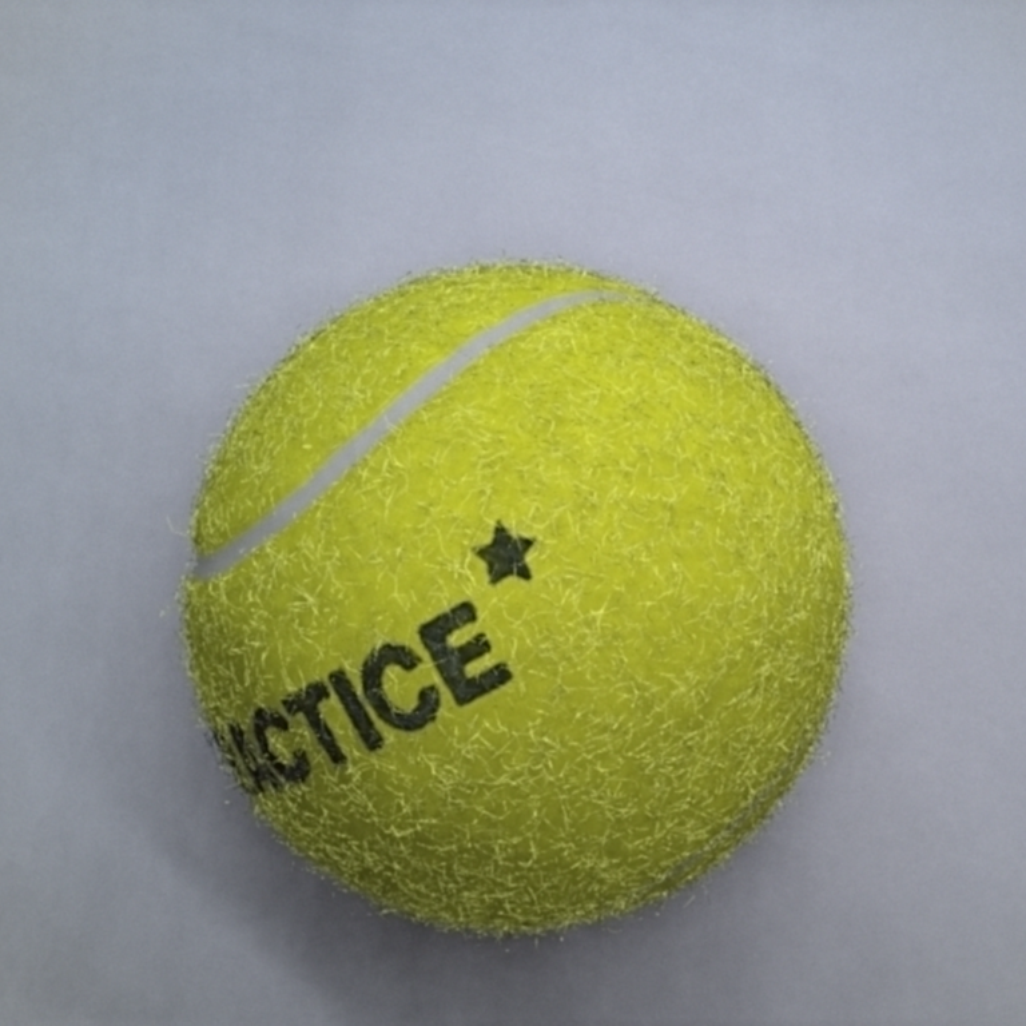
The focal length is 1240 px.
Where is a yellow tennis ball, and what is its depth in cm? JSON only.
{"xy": [397, 644], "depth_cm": 9.5}
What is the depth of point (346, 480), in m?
0.099
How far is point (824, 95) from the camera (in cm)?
18.7
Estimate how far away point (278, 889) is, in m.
0.148
